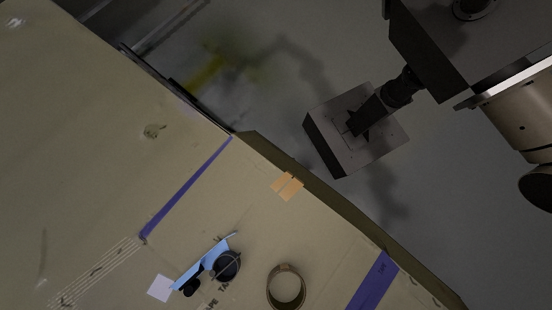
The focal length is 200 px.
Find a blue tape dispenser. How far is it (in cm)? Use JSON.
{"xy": [223, 261], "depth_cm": 55.1}
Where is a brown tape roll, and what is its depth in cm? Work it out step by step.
Location: (300, 299)
Endpoints: (265, 287), (306, 287)
Size in pixels = 306 - 265 = 41 px
Actual size ≈ 9.9 cm
Depth = focal length · actual size / size in pixels = 200 · 9.9 / 41 = 48.3 cm
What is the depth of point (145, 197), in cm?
59.0
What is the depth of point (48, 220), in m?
0.567
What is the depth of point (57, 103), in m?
0.650
